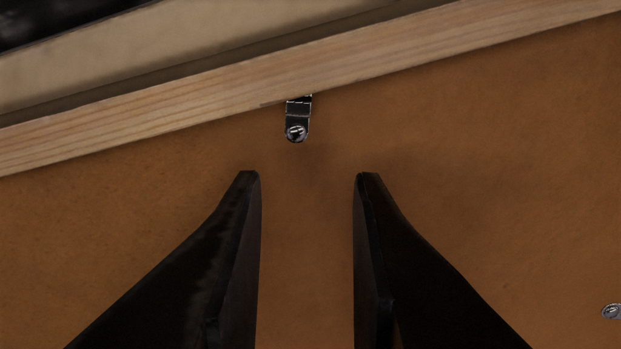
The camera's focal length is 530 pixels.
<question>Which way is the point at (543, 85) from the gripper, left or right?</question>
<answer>right</answer>
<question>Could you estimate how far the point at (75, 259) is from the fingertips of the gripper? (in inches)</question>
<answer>3.6</answer>
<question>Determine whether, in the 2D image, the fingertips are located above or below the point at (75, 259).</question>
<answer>above</answer>
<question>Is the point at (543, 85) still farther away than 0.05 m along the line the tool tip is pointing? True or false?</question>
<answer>false</answer>
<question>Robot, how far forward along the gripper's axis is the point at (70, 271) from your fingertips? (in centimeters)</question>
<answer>2.8</answer>
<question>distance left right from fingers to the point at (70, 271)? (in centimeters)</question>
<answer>left: 8.5</answer>
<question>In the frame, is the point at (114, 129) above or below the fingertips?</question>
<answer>above</answer>
